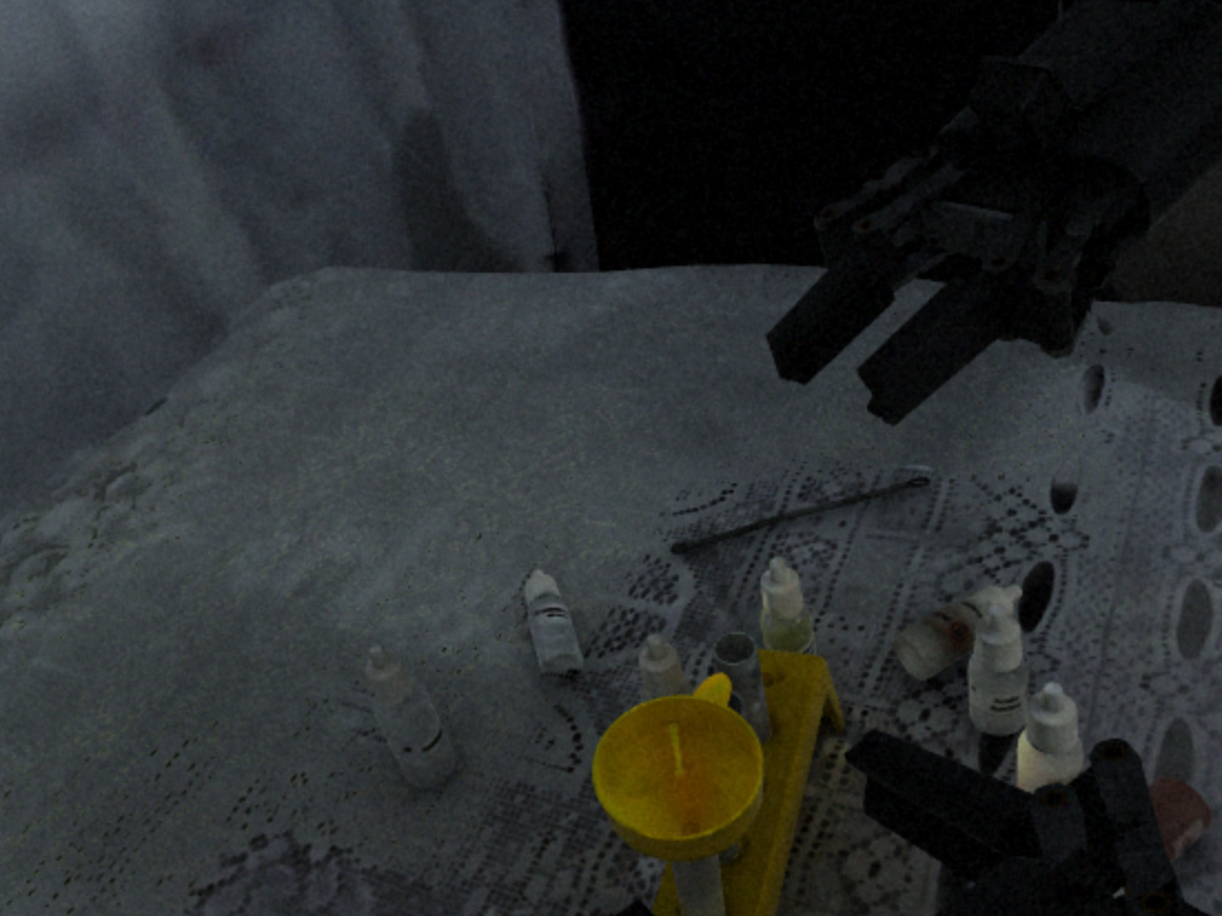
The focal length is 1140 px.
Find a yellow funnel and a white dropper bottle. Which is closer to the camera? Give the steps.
Yellow funnel: at (704, 770), depth ~ 37.4 cm
White dropper bottle: at (996, 717), depth ~ 48.4 cm
Compare the depths: 37.4 < 48.4
Closer: yellow funnel
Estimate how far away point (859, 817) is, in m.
0.478
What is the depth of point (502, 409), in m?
0.793
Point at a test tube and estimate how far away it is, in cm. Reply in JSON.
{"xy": [708, 892], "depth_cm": 38.4}
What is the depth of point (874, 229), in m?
0.436
